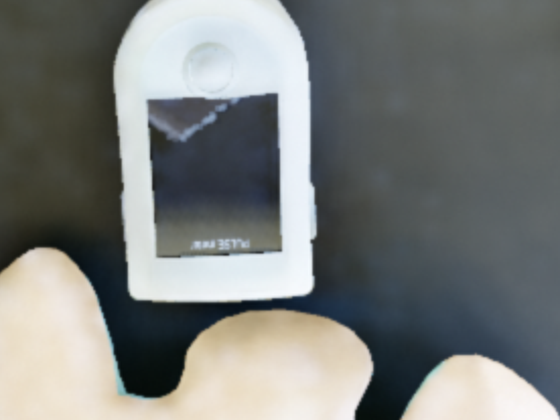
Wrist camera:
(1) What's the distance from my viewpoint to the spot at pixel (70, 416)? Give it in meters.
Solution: The depth is 0.249 m.
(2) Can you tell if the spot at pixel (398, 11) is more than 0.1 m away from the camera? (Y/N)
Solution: Y
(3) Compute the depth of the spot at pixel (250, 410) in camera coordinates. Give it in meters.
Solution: Estimated at 0.240 m.
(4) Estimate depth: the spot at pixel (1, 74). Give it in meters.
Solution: Looks like 0.259 m.
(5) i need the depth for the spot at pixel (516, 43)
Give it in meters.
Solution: Close to 0.259 m.
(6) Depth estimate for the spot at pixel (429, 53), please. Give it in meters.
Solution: Depth: 0.259 m.
